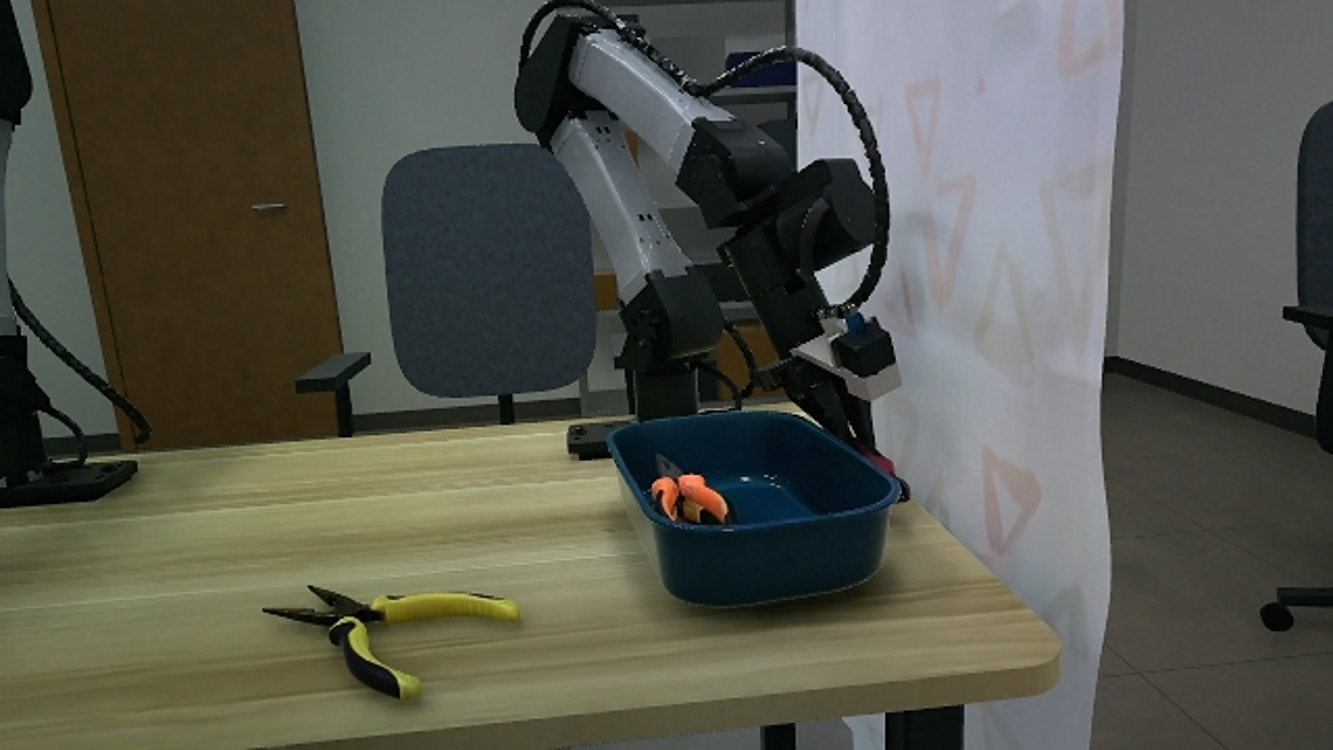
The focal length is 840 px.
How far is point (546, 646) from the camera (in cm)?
47.1
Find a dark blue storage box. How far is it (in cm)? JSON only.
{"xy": [784, 494], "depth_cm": 67.2}
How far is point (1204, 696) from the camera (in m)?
1.589
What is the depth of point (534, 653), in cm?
46.6
